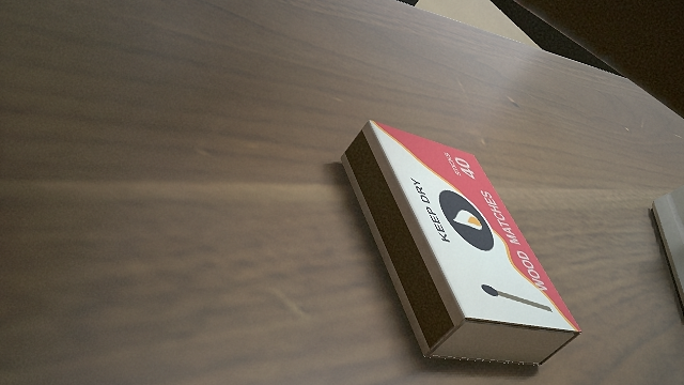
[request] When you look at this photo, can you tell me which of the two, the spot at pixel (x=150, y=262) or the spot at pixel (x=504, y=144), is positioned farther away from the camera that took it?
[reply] The more distant is the spot at pixel (x=504, y=144).
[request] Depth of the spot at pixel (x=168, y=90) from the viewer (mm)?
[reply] Around 138 mm.
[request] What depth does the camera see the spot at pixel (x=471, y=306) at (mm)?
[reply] Its depth is about 119 mm.
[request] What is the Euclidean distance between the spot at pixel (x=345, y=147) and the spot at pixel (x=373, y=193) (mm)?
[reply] Close to 24 mm.
